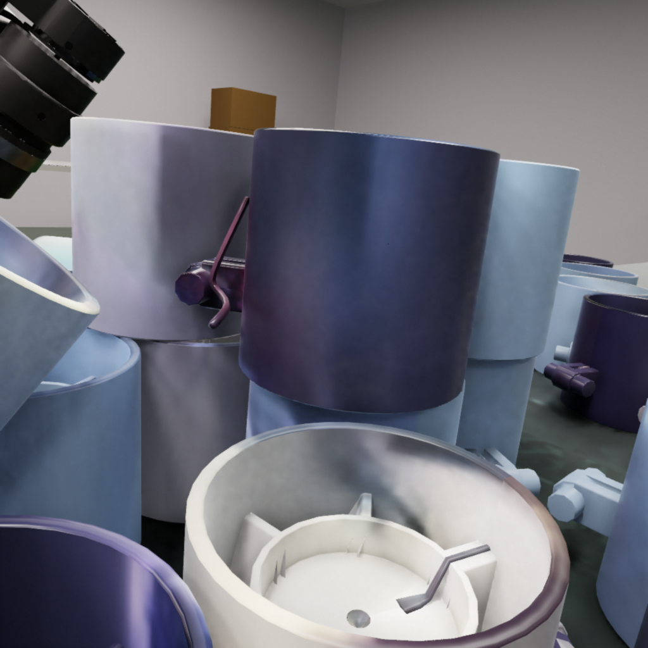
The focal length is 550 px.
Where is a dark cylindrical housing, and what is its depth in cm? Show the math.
Position in the image: (340, 307)
Endpoints: (307, 404), (351, 131)
Apparent size = sqrt((351 - 307)^2 + (404 - 131)^2) = 277 px
Physical size: about 5.5 cm
Depth = focal length * physical size / apparent size = 550 * 5.5 / 277 = 10.9 cm
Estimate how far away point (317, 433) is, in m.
0.108
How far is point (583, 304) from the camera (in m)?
0.274
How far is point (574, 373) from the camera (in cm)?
25.7
